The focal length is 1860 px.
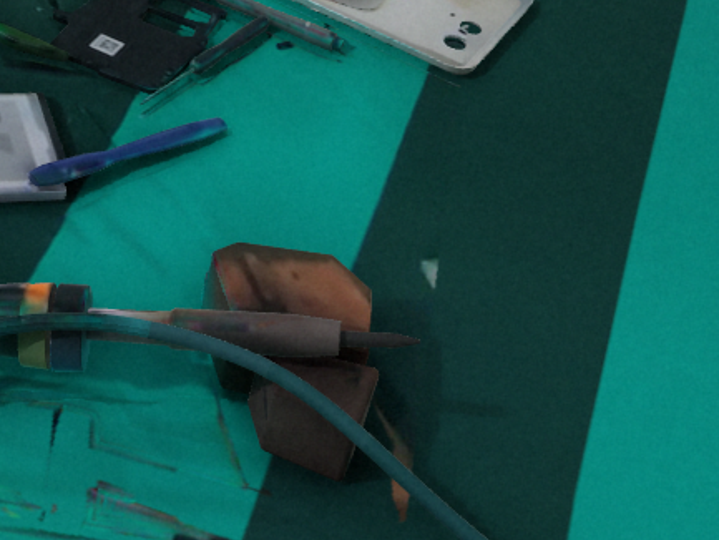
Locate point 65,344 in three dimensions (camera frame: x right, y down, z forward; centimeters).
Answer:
(-8.2, 2.1, 52.4)

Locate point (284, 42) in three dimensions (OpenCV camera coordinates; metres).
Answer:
(-0.028, -0.086, 0.705)

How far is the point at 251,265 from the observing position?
561 millimetres

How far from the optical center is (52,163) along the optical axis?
2.001 ft

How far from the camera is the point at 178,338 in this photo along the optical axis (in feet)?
1.714

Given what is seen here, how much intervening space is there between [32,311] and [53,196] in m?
0.092

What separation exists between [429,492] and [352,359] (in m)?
0.050

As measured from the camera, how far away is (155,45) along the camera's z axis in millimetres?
683

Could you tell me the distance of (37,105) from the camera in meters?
0.638

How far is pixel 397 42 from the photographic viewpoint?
71.4 centimetres

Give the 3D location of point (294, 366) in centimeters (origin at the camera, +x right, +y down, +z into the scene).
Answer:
(-1.9, 2.8, 53.8)

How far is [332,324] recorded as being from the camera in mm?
534

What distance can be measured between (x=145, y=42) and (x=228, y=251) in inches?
5.83

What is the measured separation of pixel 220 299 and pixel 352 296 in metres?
0.040

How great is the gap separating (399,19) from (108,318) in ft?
0.839

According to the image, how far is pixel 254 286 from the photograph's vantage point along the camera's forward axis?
554 millimetres

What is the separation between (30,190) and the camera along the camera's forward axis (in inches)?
23.80
